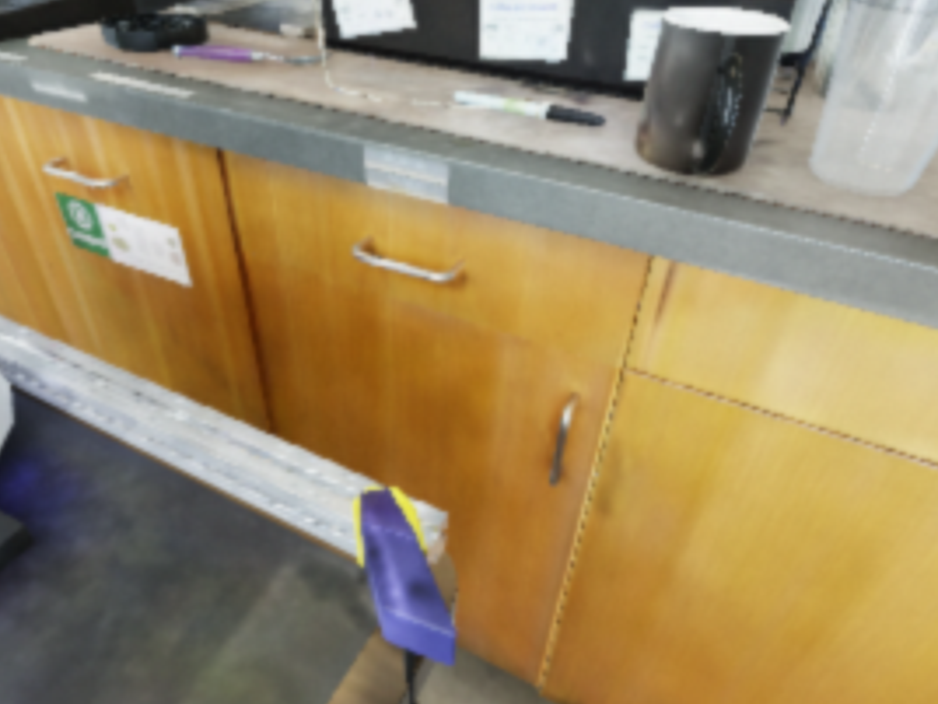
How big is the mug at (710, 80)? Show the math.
True size ≈ 12.8 cm
Edges: (687, 175), (729, 7)
Size in pixels = √((729 − 687)² + (175 − 7)²) = 173 px
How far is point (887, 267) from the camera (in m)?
0.386
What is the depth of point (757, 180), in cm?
46.3
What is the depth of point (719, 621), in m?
0.645
